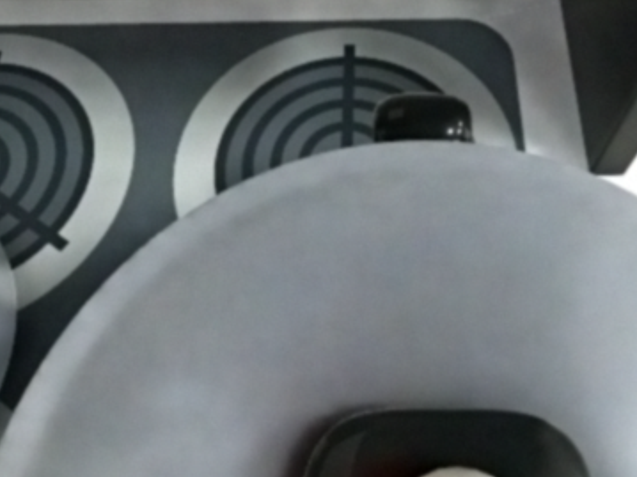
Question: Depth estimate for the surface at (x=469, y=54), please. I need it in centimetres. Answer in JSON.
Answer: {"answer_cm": 24.2}

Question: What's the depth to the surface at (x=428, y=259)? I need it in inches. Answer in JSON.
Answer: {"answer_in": 4.0}

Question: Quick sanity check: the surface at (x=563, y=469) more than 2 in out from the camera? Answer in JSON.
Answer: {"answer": true}

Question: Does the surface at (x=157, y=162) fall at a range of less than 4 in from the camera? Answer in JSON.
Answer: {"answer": false}

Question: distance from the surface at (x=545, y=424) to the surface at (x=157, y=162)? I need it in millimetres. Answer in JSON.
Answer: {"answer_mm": 181}

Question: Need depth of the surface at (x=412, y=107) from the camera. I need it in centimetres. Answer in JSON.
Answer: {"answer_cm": 12.9}

